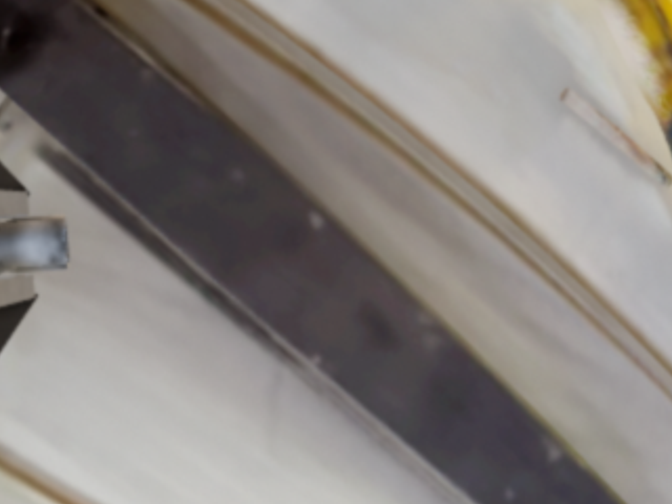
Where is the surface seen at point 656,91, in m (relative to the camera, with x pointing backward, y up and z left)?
(-0.261, 0.072, -0.142)

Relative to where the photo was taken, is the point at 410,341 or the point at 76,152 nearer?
the point at 76,152

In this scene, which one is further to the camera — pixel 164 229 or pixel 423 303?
pixel 423 303

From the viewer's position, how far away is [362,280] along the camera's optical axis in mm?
244

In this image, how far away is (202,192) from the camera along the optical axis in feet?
0.74

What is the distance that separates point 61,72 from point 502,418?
0.22 meters

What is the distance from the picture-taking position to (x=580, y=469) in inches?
11.07

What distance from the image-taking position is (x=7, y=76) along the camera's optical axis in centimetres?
20.1

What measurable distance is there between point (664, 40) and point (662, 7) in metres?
0.01

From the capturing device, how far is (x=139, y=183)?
21.7 cm

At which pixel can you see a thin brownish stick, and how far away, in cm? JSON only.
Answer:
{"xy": [610, 127], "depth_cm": 27.6}

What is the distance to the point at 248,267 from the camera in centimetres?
23.0

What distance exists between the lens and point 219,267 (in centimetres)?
22.7

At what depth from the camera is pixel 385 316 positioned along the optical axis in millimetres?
247

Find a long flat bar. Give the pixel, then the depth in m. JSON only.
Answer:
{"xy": [17, 51], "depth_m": 0.202}

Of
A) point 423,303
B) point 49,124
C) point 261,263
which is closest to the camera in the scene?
point 49,124

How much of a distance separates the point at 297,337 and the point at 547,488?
0.461 feet

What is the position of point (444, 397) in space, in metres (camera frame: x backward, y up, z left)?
(-0.256, -0.058, -0.044)

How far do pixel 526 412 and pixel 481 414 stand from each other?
23 millimetres
